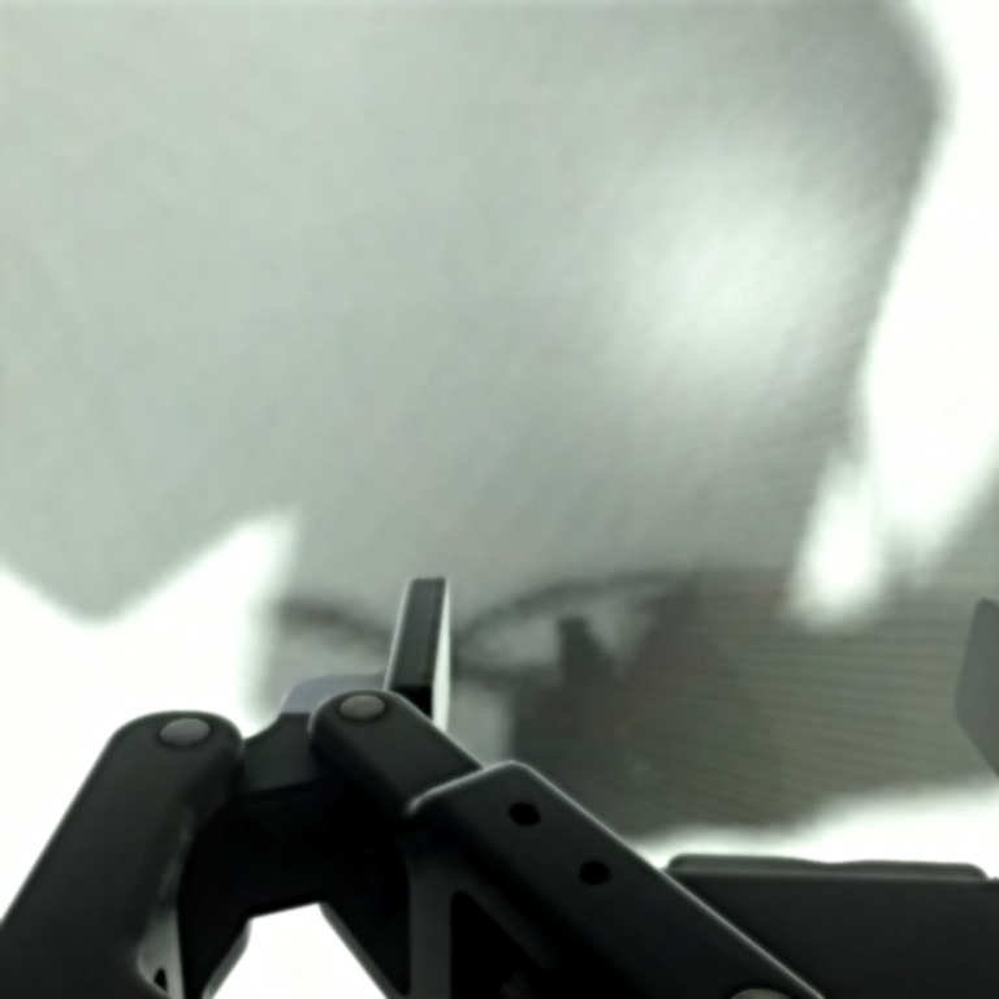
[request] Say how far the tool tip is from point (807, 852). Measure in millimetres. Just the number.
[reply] 145
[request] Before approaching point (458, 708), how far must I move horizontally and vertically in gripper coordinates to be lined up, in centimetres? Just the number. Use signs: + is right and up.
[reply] [-4.5, -6.4]
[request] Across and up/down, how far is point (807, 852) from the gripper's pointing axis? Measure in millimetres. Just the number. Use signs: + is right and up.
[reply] [51, -110]
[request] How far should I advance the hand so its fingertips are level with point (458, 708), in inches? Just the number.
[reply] 3.1
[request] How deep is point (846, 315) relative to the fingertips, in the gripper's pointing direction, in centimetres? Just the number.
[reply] 7.5
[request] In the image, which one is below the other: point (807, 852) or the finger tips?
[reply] point (807, 852)
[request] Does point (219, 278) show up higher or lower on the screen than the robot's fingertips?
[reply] higher
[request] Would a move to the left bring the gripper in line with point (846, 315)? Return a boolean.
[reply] false
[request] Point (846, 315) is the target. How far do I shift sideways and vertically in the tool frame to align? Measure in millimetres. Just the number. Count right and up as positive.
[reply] [43, 39]
